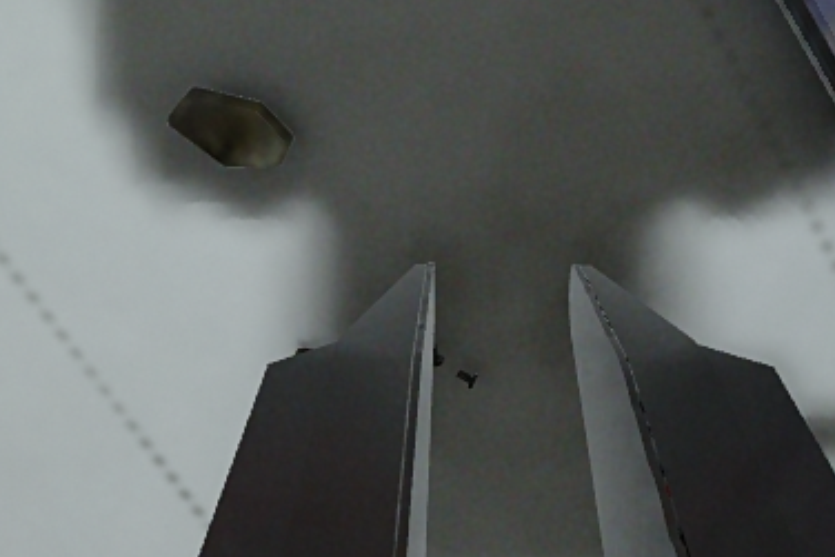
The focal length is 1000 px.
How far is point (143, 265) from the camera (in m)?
0.135
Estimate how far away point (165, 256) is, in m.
0.135
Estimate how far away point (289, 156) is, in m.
0.131
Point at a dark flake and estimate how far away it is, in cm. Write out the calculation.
Location: (218, 114)
Edges: (186, 93), (281, 162)
Size in pixels = sqrt((281 - 186)^2 + (162 - 93)^2) = 117 px
Real size ≈ 1.5 cm
Distance = focal length * real size / size in pixels = 1000 * 1.5 / 117 = 12.8 cm
